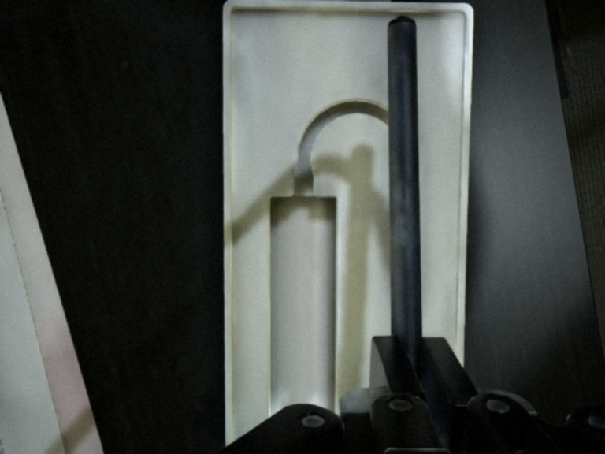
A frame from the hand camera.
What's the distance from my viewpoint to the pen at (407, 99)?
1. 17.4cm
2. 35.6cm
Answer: 1
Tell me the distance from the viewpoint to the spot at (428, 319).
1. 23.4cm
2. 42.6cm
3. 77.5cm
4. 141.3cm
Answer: 1
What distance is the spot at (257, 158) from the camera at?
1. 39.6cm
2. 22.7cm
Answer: 2
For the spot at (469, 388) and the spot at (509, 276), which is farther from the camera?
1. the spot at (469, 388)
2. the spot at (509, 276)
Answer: 2
